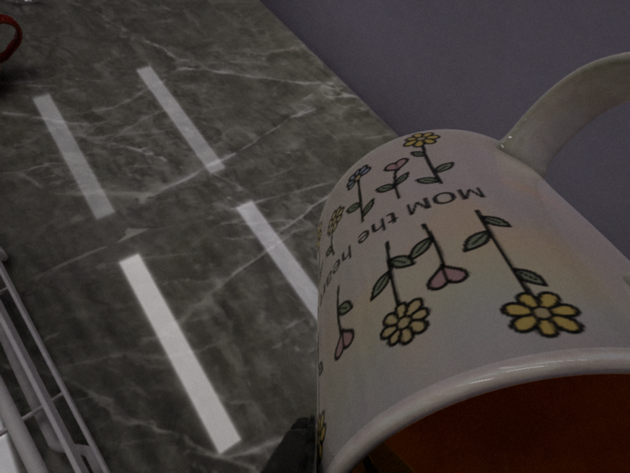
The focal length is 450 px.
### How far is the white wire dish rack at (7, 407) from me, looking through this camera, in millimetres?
166mm.

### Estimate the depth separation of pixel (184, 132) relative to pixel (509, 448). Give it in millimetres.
310mm.

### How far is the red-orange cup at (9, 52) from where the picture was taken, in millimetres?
447mm.

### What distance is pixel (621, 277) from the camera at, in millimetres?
84mm.

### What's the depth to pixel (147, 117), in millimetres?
455mm.

